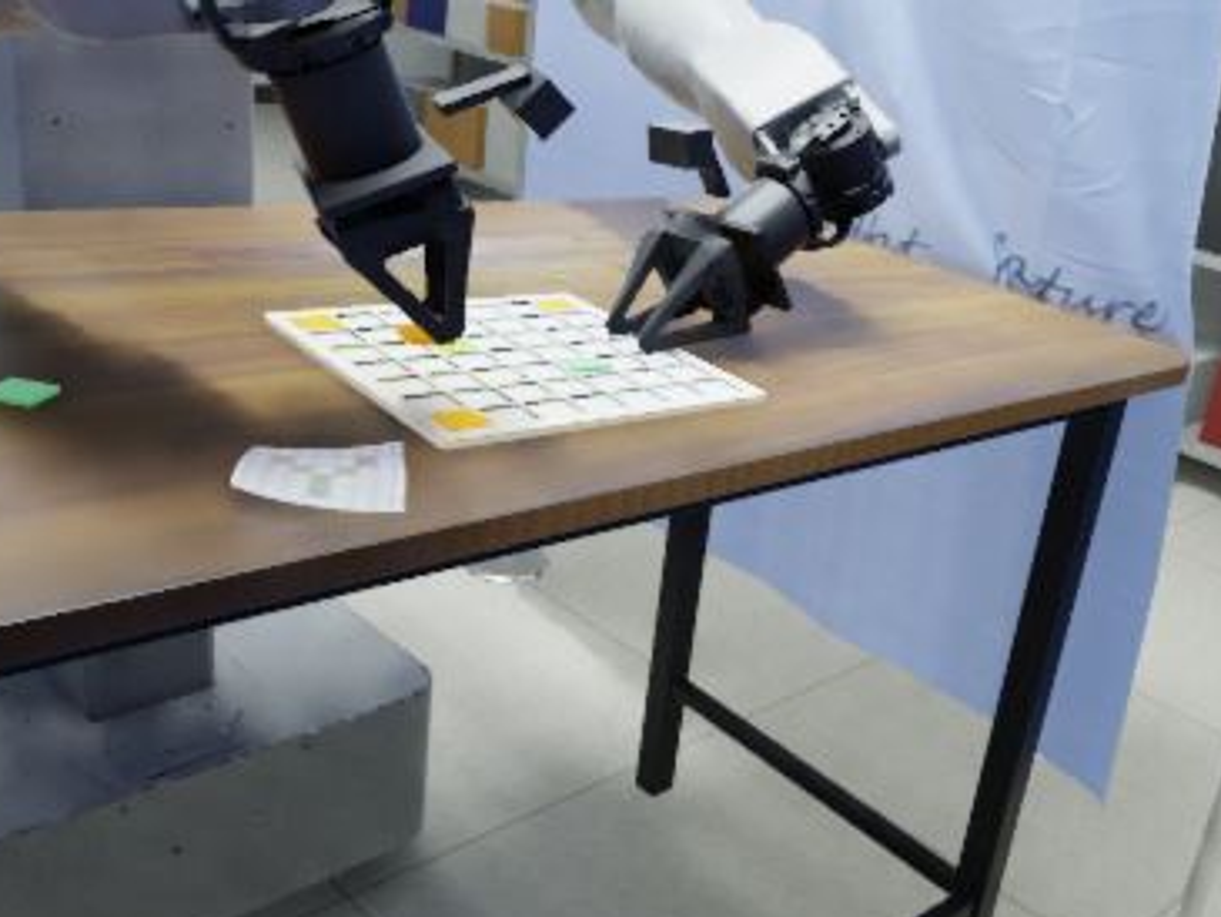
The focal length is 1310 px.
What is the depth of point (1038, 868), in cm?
163.5
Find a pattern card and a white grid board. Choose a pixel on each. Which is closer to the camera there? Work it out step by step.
Pattern card: pixel (309, 480), depth ~ 61.5 cm
White grid board: pixel (530, 399), depth ~ 74.8 cm
Depths: 61.5 < 74.8
Closer: pattern card
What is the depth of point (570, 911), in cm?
143.5
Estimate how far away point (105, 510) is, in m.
0.559
